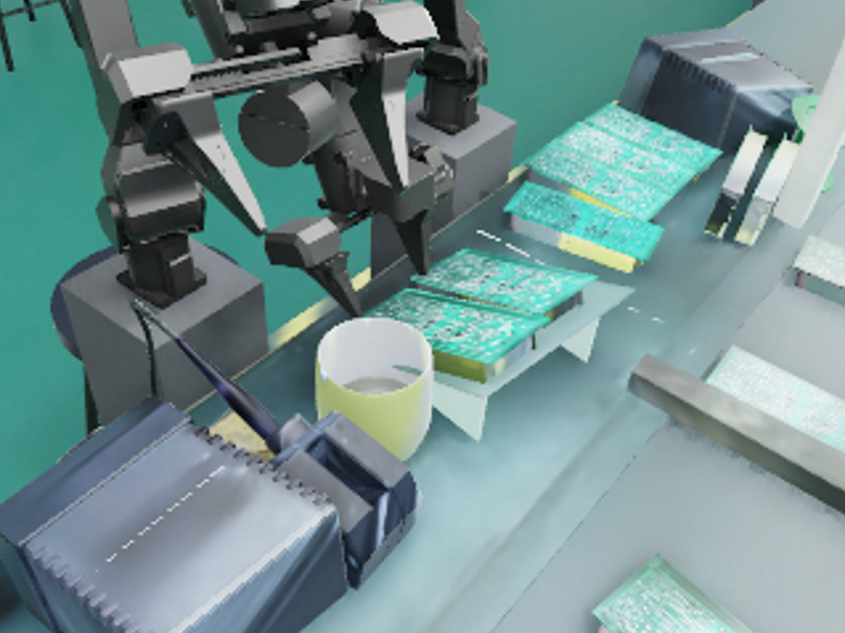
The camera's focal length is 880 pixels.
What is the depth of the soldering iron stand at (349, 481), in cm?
69.7
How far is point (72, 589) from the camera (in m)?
0.54
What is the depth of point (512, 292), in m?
0.82
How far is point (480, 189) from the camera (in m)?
1.23
